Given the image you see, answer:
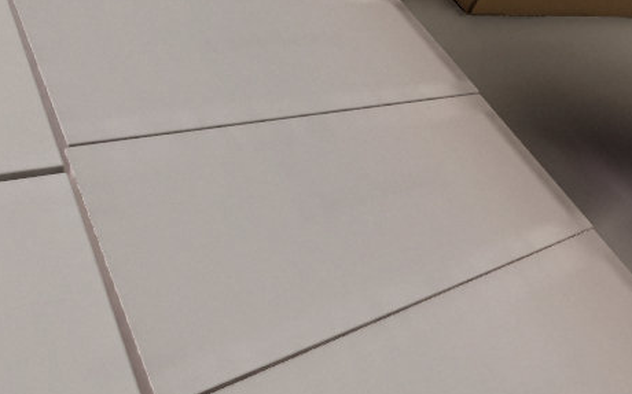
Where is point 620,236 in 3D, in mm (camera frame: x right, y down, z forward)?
(154, 20, 275)

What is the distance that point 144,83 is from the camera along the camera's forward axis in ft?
0.370

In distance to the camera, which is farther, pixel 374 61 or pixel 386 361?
pixel 374 61

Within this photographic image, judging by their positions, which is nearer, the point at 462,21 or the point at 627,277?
the point at 627,277

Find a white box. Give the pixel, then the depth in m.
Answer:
(291,52), 0.134 m

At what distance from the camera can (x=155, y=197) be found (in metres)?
0.097

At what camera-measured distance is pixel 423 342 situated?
9.4 centimetres

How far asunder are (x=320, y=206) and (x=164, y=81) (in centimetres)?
4.0

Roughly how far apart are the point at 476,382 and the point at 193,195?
0.056 metres

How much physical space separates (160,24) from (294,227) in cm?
5.7

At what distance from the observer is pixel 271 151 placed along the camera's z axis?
0.366 ft

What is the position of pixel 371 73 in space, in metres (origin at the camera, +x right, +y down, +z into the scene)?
(0.014, -0.031, 0.139)

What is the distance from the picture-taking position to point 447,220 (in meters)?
0.114

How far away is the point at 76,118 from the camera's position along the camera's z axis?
0.102m

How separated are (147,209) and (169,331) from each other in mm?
21

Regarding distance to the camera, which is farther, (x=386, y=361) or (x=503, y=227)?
(x=503, y=227)

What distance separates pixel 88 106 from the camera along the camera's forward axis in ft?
0.344

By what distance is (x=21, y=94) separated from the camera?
0.102m
